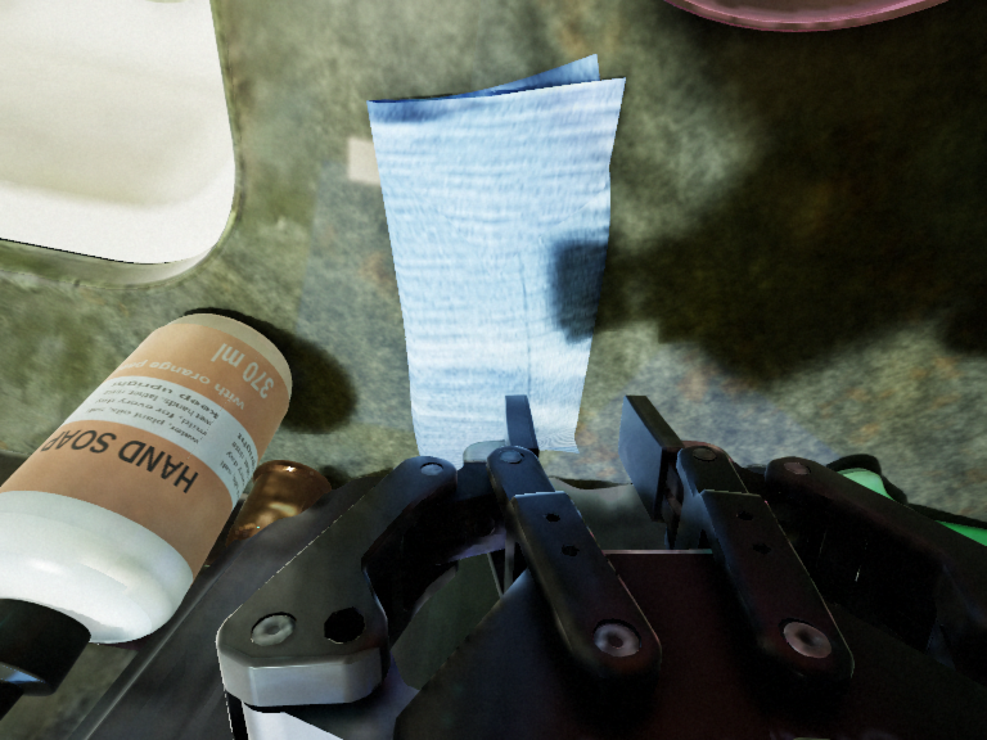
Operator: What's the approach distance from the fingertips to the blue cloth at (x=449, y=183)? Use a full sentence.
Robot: Looking down the gripper's axis, the fingertips are behind the blue cloth at (x=449, y=183) by 4.2cm.
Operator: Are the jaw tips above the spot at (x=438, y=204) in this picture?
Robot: No.
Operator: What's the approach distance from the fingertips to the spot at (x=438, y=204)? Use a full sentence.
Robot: Looking down the gripper's axis, the fingertips are behind the spot at (x=438, y=204) by 4.8cm.
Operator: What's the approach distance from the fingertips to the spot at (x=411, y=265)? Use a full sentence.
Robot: Looking down the gripper's axis, the fingertips are behind the spot at (x=411, y=265) by 5.7cm.
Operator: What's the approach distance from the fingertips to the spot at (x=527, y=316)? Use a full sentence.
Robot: Looking down the gripper's axis, the fingertips are behind the spot at (x=527, y=316) by 5.7cm.
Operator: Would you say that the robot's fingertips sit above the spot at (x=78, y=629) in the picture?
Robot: Yes.
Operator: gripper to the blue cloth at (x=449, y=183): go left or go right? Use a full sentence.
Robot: Aligning the TCP with the blue cloth at (x=449, y=183) requires a shift to the left.
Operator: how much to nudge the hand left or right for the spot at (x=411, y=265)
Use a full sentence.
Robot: The left-right offset of the spot at (x=411, y=265) with respect to the end effector is 5.5cm left.
